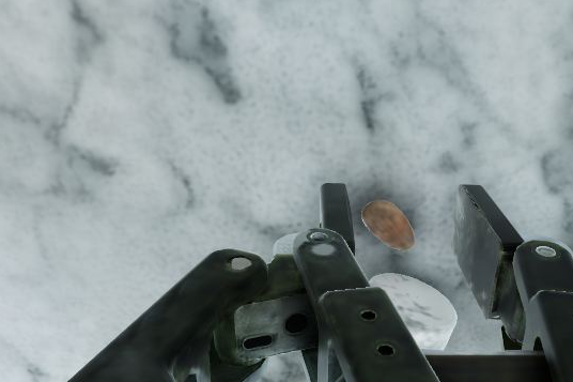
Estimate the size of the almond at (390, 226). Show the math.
True size ≈ 2.0 cm
Edges: (367, 203), (412, 248)
Apparent size = sqrt((412 - 367)^2 + (248 - 203)^2) = 64 px
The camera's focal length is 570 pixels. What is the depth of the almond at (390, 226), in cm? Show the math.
Depth = focal length * true size / apparent size = 570 * 2.0 / 64 = 17.8 cm
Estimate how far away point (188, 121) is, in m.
0.166
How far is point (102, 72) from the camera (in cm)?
16.0
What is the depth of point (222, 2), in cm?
15.3
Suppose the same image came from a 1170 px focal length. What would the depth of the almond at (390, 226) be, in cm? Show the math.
Depth = focal length * true size / apparent size = 1170 * 2.0 / 64 = 36.6 cm
